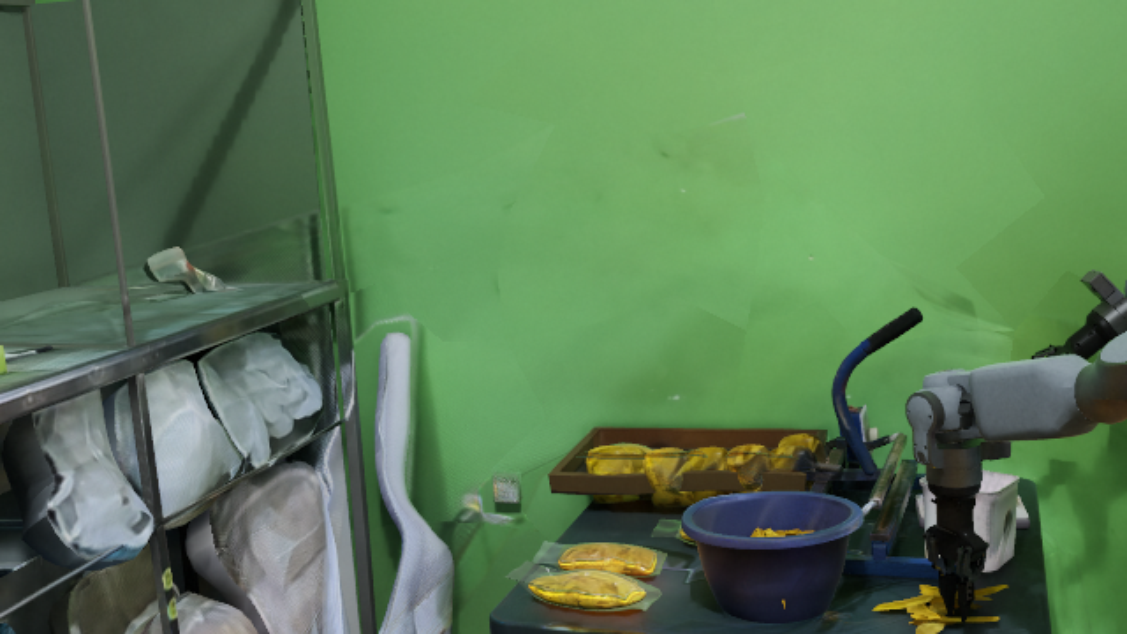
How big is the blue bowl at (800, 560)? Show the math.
True span ~ 21.1 cm
Edges: (699, 557), (844, 557)
Span in pixels = 844 - 699 = 145 px
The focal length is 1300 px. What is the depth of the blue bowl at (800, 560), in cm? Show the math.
Distance = focal length * true span / span in pixels = 1300 * 21.1 / 145 = 189.2 cm
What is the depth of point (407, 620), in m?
2.796
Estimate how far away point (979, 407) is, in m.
1.663
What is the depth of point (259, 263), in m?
2.964
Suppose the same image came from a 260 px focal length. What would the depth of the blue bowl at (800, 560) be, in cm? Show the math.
Distance = focal length * true span / span in pixels = 260 * 21.1 / 145 = 37.8 cm
